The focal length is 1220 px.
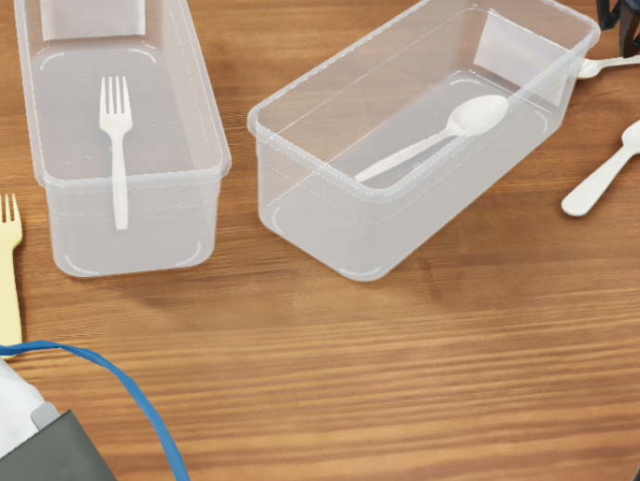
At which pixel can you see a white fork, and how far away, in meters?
(120, 123), 1.007 meters

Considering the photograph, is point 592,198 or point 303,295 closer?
point 303,295

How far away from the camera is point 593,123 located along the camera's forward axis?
107.5cm

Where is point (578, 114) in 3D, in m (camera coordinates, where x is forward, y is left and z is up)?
(1.083, -0.230, 0.111)

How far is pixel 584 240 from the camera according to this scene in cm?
95.9

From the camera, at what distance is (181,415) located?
79.5 centimetres

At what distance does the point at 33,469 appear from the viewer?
0.526 m

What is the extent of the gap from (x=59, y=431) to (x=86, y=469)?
20mm

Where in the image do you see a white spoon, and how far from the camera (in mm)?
(472, 113), 1054 mm

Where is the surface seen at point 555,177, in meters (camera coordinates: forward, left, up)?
(1.014, -0.195, 0.052)

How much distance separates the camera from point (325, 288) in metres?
0.893

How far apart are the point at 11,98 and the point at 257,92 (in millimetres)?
208

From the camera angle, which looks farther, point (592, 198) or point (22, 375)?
point (592, 198)

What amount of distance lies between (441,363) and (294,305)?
0.113 meters

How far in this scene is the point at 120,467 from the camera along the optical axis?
0.761 metres

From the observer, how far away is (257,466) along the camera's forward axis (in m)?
0.771

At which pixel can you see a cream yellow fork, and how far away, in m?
(11, 327), 0.826 m

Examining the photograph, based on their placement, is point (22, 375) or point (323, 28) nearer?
point (22, 375)

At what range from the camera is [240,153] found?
1.000 m
